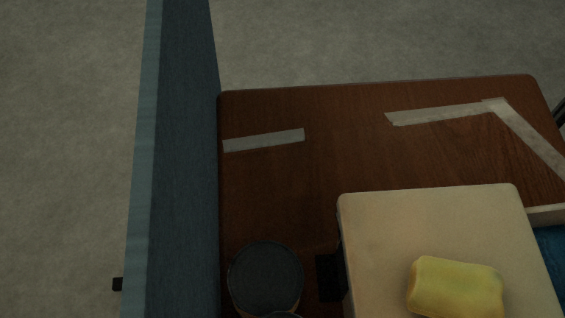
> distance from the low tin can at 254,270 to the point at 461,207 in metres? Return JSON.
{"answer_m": 0.177}
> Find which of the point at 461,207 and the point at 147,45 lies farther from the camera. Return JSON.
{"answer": "point at 461,207"}
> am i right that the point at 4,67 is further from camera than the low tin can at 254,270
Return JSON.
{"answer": true}
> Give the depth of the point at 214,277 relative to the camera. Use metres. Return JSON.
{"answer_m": 0.389}
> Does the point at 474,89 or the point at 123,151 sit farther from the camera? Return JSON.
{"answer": "point at 123,151"}
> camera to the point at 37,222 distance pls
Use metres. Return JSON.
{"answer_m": 1.159}
